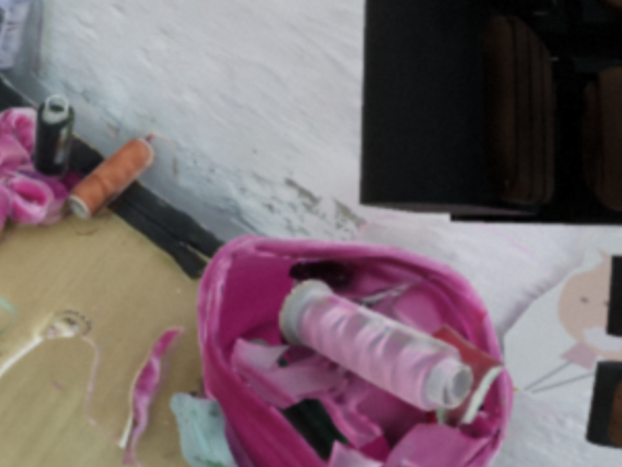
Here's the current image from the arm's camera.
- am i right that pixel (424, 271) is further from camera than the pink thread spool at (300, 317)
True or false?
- true
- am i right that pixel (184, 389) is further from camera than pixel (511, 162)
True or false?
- true
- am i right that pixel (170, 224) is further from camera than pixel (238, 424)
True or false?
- true
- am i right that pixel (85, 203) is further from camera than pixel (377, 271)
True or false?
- true
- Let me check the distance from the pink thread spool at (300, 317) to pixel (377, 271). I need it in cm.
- 5.0 centimeters
